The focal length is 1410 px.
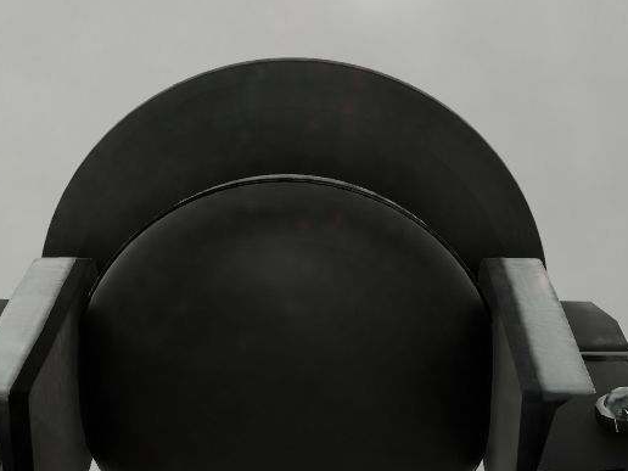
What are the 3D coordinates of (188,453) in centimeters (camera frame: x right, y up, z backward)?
(-1.3, -2.2, -14.2)

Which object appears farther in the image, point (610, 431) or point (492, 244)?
point (492, 244)

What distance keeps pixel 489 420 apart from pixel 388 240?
0.076 feet

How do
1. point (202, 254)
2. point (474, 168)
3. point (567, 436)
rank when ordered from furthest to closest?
1. point (474, 168)
2. point (202, 254)
3. point (567, 436)

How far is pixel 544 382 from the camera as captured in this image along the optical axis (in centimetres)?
12.4

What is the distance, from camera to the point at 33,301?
5.63 inches

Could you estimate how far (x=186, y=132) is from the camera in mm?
155

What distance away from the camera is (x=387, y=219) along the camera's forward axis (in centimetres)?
14.0

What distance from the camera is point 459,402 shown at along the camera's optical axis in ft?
0.467

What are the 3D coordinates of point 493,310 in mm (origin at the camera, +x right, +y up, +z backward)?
(18, -8, -144)

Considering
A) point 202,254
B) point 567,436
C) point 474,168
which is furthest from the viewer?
point 474,168

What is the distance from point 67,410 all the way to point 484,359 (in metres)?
0.042

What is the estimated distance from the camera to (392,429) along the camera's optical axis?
0.141 meters

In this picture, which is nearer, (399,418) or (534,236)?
(399,418)

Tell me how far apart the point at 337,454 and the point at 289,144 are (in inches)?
1.35

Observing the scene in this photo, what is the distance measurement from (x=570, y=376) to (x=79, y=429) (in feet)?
0.172

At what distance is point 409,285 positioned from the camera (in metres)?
0.138

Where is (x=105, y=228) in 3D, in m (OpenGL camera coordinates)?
(-0.023, 0.001, -0.158)

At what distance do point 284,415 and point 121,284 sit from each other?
0.068 ft

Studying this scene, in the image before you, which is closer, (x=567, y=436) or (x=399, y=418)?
(x=567, y=436)

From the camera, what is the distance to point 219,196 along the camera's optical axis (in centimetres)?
14.0

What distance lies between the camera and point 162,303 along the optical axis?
0.453 feet
